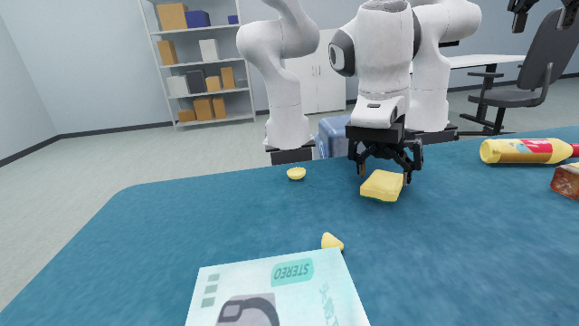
Q: What's the distance to the yellow sponge @ (x=383, y=183) from the camera position? Tell me briefly.
A: Approximately 56.8 centimetres.
Q: In terms of distance to the camera, which is greater: the large yellow bottle @ (x=505, y=149) or the surface at (x=88, y=293)? Tell me briefly.
A: I'd go with the large yellow bottle @ (x=505, y=149).
Q: Check whether the surface at (x=266, y=244) lies at a greater depth than the surface at (x=365, y=278). Write 1 for yes and 0 for no.
A: 1
Q: Report the depth value at the surface at (x=166, y=214). Tell me briefly.
A: It's about 58.5 centimetres away.
Q: How far off is the large yellow bottle @ (x=505, y=149) from the yellow sponge @ (x=383, y=183)? Tell me briefly.
A: That's roughly 32.3 centimetres.
